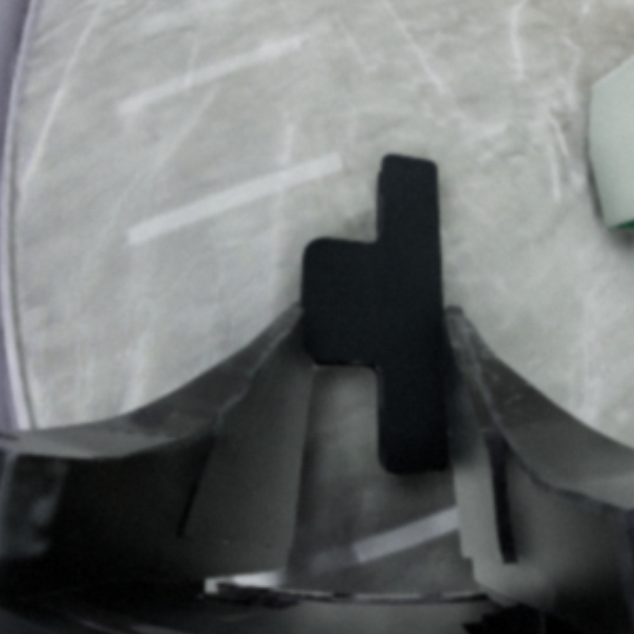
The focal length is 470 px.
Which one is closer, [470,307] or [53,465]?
[53,465]

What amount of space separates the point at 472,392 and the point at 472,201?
0.091m

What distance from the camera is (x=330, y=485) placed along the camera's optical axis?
5.67 inches

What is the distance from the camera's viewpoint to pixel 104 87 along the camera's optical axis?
0.619 ft

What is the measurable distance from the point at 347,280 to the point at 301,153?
0.193 feet

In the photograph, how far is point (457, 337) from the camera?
0.367 ft

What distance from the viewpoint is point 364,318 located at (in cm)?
13.5

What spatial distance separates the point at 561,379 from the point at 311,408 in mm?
80

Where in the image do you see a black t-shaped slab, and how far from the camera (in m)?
[345,299], 0.135 m

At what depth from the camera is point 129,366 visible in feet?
0.529

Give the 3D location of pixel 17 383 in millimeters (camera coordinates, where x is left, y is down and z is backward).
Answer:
(133, 34, -182)

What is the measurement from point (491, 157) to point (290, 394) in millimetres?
109

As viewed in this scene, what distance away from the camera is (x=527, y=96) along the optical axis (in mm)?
157

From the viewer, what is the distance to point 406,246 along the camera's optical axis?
14.2 cm

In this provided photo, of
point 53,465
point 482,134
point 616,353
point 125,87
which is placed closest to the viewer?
point 53,465

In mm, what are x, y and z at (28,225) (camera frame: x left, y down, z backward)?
(128, -33, -181)

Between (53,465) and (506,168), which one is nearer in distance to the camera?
(53,465)

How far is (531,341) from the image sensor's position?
0.465 feet
